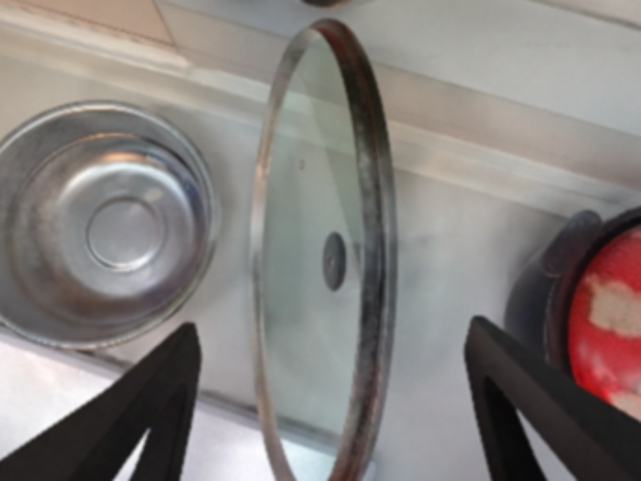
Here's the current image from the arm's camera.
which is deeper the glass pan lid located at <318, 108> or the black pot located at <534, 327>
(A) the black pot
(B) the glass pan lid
A

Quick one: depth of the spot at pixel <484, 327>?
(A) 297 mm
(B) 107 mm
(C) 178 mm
B

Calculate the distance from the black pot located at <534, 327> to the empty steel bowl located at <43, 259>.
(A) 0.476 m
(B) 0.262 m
A

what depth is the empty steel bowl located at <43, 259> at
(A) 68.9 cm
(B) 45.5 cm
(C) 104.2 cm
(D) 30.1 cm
B

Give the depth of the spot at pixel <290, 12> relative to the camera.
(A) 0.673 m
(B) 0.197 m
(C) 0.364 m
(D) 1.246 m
C

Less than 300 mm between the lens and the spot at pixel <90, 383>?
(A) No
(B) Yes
A

